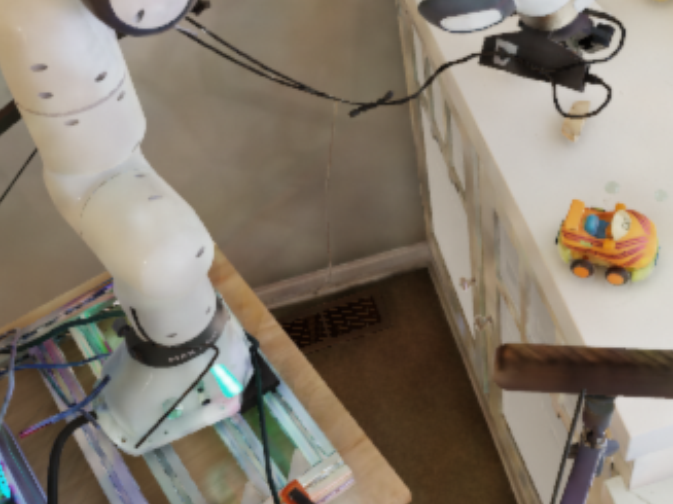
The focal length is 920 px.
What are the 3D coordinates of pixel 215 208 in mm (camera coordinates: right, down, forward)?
(-291, -104, 2229)

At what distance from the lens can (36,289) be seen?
2.30 m

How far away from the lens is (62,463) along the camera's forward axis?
1.31 metres

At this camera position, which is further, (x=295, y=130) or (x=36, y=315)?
(x=295, y=130)

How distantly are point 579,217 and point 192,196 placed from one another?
1.25 metres

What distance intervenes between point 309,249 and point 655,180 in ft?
4.32

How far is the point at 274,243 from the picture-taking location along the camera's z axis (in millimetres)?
2374

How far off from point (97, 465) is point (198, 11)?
0.80m

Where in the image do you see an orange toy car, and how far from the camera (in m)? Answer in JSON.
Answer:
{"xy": [599, 243], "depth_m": 1.097}

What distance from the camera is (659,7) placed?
4.671 ft

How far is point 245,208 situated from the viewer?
2253mm

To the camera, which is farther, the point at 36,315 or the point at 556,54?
the point at 36,315

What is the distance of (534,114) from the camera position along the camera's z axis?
132.0cm

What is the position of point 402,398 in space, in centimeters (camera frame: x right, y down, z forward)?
(16.7, 36.9, 231.1)

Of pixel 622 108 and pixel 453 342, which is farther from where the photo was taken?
pixel 453 342

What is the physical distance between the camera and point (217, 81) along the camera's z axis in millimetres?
1945

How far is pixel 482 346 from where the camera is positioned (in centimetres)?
196.0

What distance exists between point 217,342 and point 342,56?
944 mm
